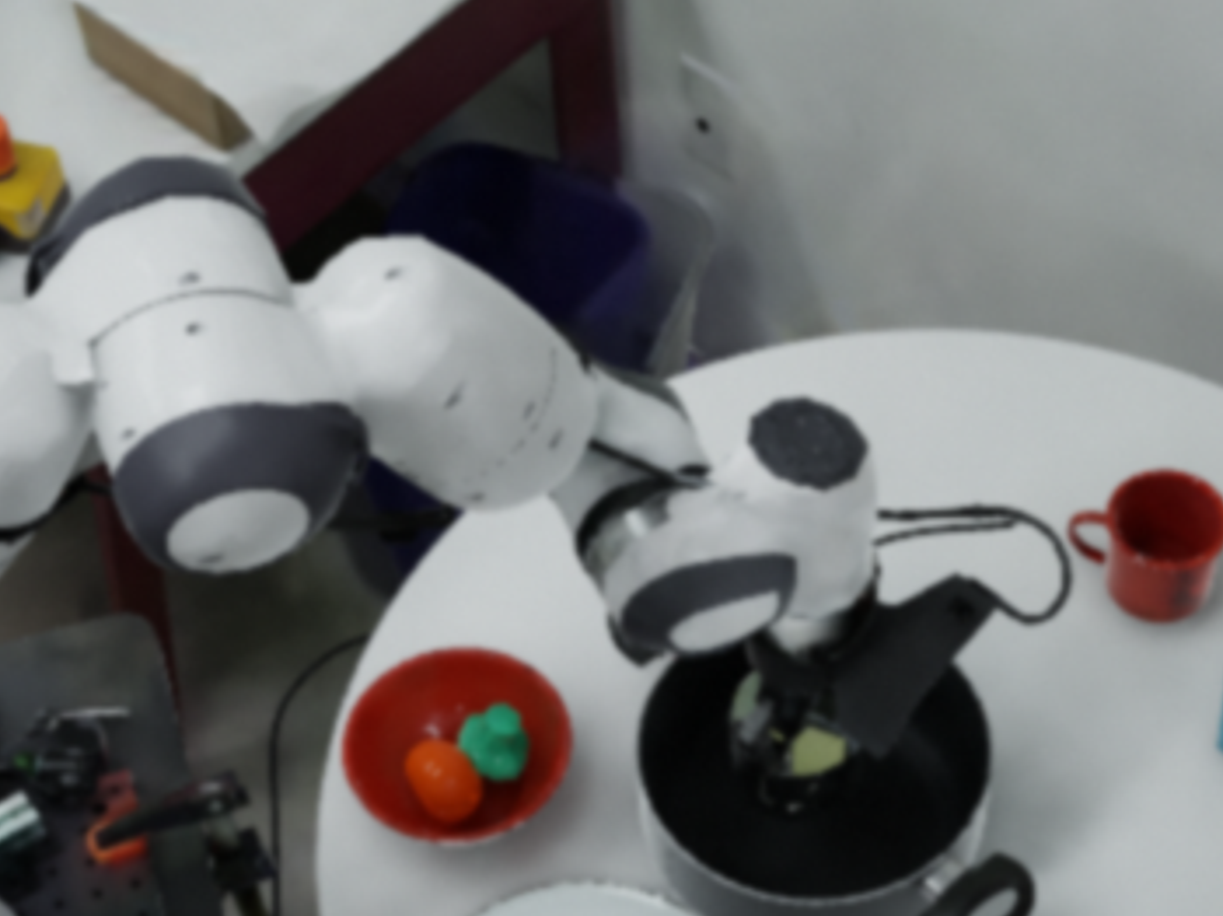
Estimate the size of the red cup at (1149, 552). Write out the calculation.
Real size ≈ 11.0 cm
Edges: (1104, 586), (1222, 499)
Size in the image = sqrt((1222 - 1104)^2 + (586 - 499)^2) = 147 px
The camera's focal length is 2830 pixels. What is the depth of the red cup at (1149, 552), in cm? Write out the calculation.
Distance from the camera = focal length * real size / size in the image = 2830 * 11.0 / 147 = 211.8 cm
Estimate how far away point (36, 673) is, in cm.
198.1
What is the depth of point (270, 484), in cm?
131.6
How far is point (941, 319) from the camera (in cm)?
281.2
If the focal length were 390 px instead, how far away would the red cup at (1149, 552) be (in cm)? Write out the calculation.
Distance from the camera = focal length * real size / size in the image = 390 * 11.0 / 147 = 29.2 cm
